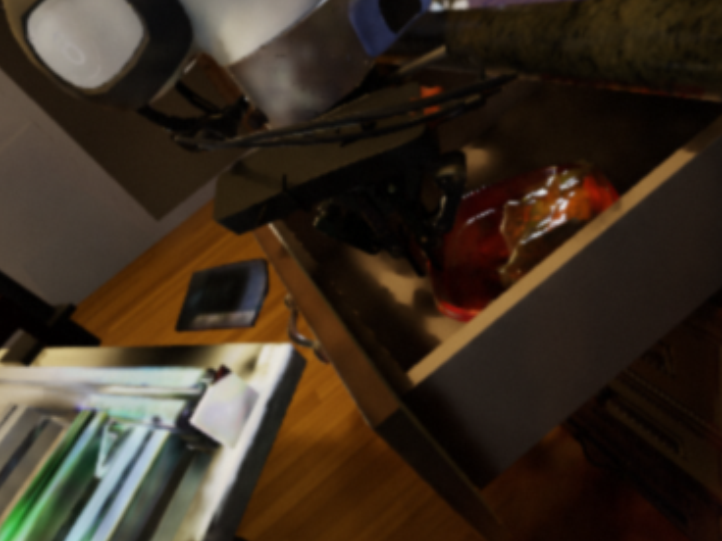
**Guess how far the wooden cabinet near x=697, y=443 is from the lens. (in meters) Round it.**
0.43 m.

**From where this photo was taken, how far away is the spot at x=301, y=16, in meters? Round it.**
0.24 m.

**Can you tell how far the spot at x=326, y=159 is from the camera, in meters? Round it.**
0.23 m.

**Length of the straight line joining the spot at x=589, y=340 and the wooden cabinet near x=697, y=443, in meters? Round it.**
0.29 m.

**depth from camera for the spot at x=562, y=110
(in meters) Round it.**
0.49 m.

